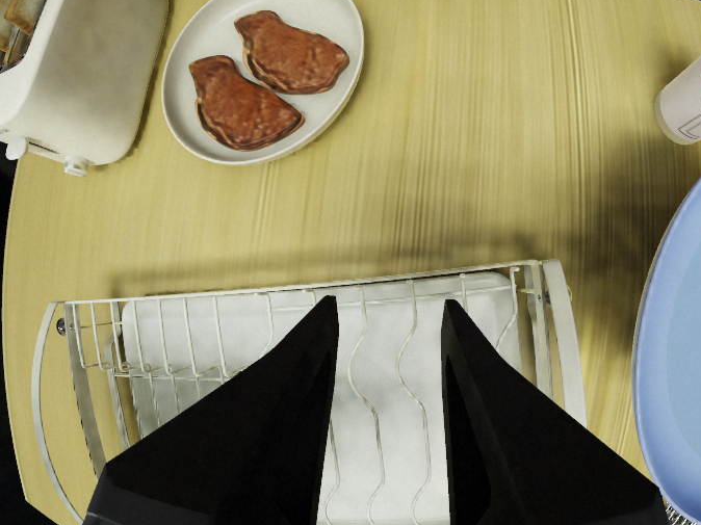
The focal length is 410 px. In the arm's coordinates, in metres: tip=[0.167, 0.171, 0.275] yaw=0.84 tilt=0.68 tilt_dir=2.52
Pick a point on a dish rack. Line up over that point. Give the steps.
Dish rack: pixel (72, 332)
Spot straight below the gripper: (419, 286)
Gap right in the image ≈ -0.312 m
Gap up in the image ≈ -0.064 m
Image right, in the arm's axes = (cos(yaw), sin(yaw)) = (cos(0.84), sin(0.84)) = (0.667, 0.745)
Image up, in the arm's axes = (-sin(yaw), cos(yaw)) = (-0.745, 0.667)
Move = gap right * image right + gap up * image up = -0.312 * (0.667, 0.745) + (-0.064) * (-0.745, 0.667) = (-0.160, -0.275) m
Goal = tip + move = (0.167, 0.171) + (-0.160, -0.275) = (0.007, -0.104) m
Distance to move = sqrt((-0.160)^2 + (-0.275)^2) = 0.318 m
Lined up before moving (within 0.02 m)? 0.318 >= 0.02, so no
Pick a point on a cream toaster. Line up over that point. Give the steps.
Cream toaster: pixel (119, 7)
Spot straight below the gripper: (419, 286)
Gap right in the image ≈ -0.303 m
Gap up in the image ≈ 0.257 m
Image right, in the arm's axes = (cos(yaw), sin(yaw)) = (cos(0.84), sin(0.84)) = (0.667, 0.745)
Image up, in the arm's axes = (-sin(yaw), cos(yaw)) = (-0.745, 0.667)
Move = gap right * image right + gap up * image up = -0.303 * (0.667, 0.745) + 0.257 * (-0.745, 0.667) = (-0.394, -0.054) m
Goal = tip + move = (0.167, 0.171) + (-0.394, -0.054) = (-0.227, 0.117) m
Distance to move = sqrt((-0.394)^2 + (-0.054)^2) = 0.398 m
Lined up before moving (within 0.02 m)? 0.398 >= 0.02, so no
